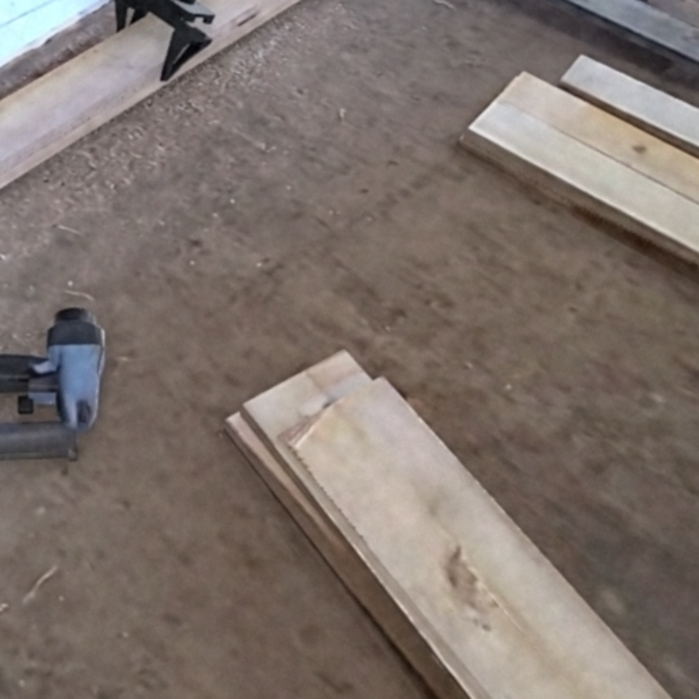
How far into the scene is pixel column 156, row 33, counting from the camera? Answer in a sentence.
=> Pixel column 156, row 33 sits 1.55 meters from the camera.
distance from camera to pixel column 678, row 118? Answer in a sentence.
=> Seen from the camera, pixel column 678, row 118 lies at a depth of 1.65 meters.
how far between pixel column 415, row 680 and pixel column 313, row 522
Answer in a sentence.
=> A straight line from pixel column 415, row 680 to pixel column 313, row 522 would be 0.18 meters long.
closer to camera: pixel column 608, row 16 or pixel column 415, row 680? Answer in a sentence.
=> Between pixel column 608, row 16 and pixel column 415, row 680, the one that comes first in depth is pixel column 415, row 680.
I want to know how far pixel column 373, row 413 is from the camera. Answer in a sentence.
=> The z-distance from the camera to pixel column 373, row 413 is 1.26 meters.
